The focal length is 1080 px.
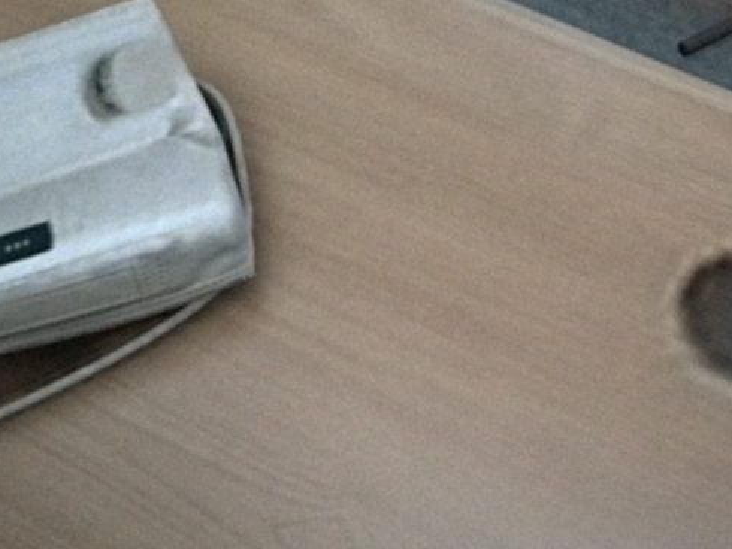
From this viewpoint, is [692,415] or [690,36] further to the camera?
[690,36]

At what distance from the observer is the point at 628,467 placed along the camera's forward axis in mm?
325

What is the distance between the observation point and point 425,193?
0.373 meters

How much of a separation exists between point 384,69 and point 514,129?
54 millimetres

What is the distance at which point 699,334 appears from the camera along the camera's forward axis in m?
0.344

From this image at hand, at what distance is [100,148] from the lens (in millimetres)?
347

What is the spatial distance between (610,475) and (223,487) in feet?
0.383

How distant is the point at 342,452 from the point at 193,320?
0.067 metres

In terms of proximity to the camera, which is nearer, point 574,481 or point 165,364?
point 574,481

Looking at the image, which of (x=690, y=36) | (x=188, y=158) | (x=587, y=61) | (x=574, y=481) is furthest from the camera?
(x=690, y=36)

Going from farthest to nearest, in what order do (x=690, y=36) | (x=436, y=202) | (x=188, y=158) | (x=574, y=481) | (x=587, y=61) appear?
(x=690, y=36) > (x=587, y=61) > (x=436, y=202) > (x=188, y=158) > (x=574, y=481)

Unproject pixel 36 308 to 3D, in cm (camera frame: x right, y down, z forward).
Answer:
(-9.5, 1.0, 32.2)

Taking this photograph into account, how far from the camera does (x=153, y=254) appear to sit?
32.2 centimetres

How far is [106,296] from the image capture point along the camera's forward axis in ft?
1.080

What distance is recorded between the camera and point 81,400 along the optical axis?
34.2 cm

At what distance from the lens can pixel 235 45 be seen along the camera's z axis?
1.334 feet

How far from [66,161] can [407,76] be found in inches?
4.96

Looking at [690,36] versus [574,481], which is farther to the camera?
[690,36]

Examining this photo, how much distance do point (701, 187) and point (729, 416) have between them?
0.280ft

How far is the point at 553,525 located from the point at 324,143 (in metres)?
0.155

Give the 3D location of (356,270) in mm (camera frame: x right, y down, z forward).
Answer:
(-3, -1, 360)

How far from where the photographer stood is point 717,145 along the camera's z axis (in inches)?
14.90

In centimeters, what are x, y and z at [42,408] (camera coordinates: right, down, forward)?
(-9.9, 4.1, 34.2)
